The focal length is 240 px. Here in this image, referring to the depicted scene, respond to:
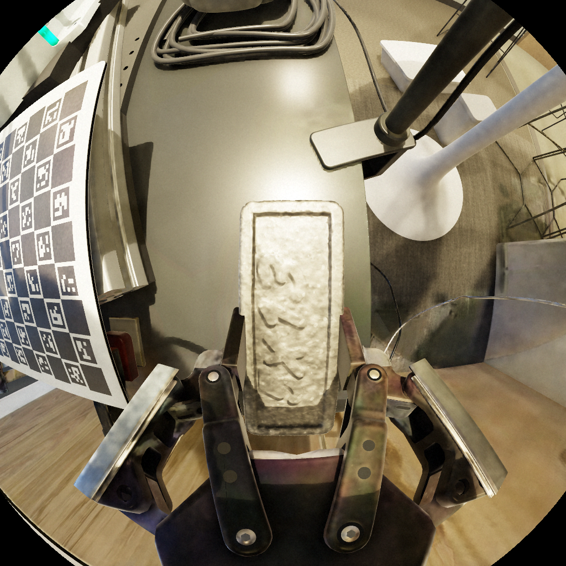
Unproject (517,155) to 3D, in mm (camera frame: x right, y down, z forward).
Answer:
(1438, -786, 830)

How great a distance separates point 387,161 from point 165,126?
0.571ft

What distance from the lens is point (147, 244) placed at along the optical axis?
149 millimetres

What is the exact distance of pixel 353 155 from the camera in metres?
0.136

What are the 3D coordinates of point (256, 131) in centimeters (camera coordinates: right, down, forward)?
(-1.8, -10.3, 14.2)

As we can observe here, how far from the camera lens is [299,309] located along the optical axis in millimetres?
114

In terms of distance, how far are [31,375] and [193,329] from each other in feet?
0.513

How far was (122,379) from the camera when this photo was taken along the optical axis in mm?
138

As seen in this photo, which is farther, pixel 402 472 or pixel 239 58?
pixel 402 472

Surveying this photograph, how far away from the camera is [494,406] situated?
541mm

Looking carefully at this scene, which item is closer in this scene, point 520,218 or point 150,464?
point 150,464

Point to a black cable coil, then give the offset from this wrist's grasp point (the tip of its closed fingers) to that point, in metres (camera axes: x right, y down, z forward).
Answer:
(206,57), offset (-0.066, -0.200, 0.000)

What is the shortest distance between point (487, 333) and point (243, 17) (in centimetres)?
144.3

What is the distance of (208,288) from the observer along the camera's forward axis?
0.150 meters

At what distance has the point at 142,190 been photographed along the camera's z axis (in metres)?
0.146

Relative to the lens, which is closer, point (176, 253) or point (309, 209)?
point (309, 209)

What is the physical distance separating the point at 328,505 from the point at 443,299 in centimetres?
111.7

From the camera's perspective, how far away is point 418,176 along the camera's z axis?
0.766m

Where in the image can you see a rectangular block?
[284, 295]
